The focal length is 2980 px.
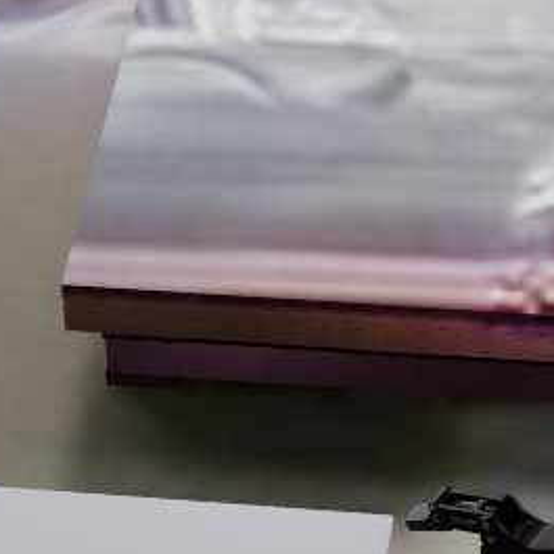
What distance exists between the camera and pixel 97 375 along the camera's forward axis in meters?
3.536

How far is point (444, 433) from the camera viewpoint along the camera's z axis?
11.261ft

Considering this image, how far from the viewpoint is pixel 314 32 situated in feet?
12.492

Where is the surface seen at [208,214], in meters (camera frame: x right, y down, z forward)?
(-0.081, -0.074, 3.515)

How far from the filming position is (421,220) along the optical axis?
11.452ft

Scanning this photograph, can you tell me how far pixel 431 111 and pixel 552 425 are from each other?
1.495 feet

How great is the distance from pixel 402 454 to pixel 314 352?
159 mm

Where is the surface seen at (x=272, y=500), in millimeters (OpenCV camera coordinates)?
(-5, 252, 3354)

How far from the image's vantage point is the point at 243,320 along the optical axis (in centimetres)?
341.4

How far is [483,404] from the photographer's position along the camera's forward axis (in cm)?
347.0

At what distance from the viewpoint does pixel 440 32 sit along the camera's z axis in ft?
12.459

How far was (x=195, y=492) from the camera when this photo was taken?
11.055 feet

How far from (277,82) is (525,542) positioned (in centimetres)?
196.4

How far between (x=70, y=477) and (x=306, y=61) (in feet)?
2.212

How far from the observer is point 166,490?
11.070 feet

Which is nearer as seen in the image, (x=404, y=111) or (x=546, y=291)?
(x=546, y=291)

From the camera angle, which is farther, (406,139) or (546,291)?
(406,139)

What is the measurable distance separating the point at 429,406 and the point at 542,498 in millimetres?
202

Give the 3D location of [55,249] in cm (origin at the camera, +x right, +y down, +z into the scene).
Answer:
(-27.7, -3.4, 373.0)

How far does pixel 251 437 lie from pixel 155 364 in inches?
5.94
